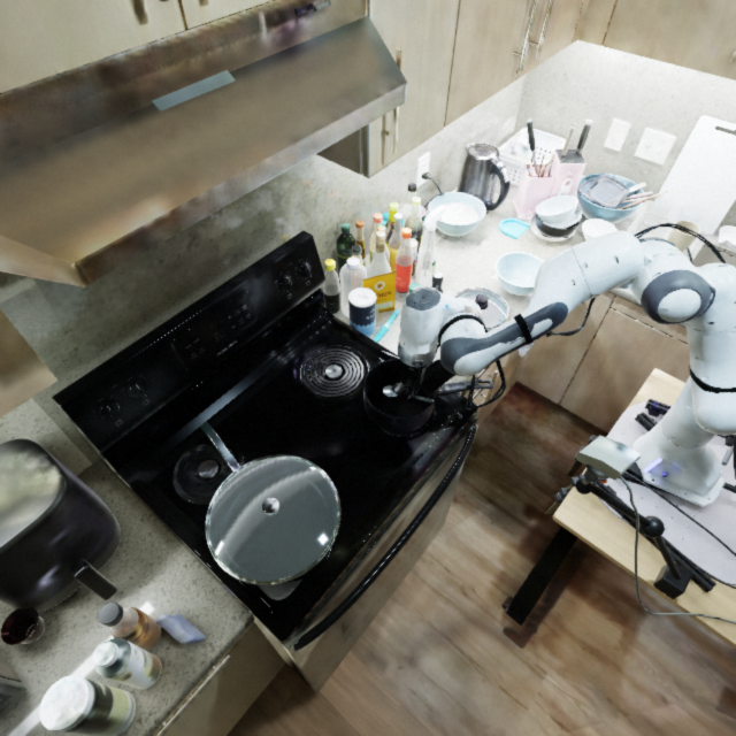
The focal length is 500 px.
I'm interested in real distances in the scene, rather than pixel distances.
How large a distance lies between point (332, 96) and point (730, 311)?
81.3 cm

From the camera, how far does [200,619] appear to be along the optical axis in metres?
1.091

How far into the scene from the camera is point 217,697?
4.287ft

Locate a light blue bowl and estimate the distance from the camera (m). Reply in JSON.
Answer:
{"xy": [454, 231], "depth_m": 1.874}

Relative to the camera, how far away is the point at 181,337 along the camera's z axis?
1195mm

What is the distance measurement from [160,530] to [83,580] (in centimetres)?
21.2

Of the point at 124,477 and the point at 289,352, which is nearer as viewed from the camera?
the point at 124,477

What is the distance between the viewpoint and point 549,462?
2291 millimetres

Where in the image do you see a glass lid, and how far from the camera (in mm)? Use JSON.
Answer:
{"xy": [267, 501], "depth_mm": 1079}

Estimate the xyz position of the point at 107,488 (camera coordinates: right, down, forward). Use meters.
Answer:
(-0.671, 0.309, 1.282)

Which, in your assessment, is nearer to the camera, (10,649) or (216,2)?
(216,2)

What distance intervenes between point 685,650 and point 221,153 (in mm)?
2214

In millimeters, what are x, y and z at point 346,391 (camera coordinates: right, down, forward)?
(-60, 67, 1406)

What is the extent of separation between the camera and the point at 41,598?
104.2cm

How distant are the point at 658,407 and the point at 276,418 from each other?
3.651 feet

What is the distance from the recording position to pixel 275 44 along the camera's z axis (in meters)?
0.769

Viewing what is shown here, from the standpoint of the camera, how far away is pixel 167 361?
3.896 ft

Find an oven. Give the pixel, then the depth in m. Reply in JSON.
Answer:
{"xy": [347, 605], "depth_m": 1.124}

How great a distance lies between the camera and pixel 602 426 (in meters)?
2.263

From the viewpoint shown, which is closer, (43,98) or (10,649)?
(43,98)
